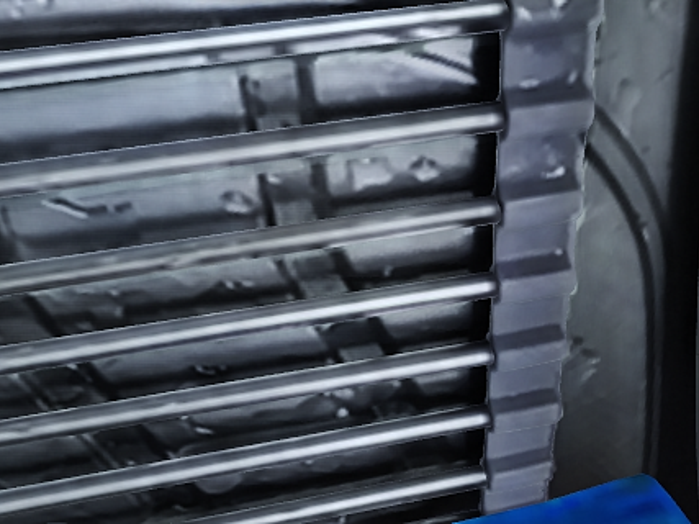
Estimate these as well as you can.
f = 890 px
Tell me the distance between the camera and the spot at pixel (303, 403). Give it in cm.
21.1 cm or so.
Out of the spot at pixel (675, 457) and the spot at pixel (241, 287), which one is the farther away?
The spot at pixel (675, 457) is more distant.
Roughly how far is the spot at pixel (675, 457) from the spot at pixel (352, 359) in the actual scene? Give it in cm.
About 10.8 cm, straight-line.
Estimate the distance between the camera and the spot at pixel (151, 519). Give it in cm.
22.2 cm, roughly.
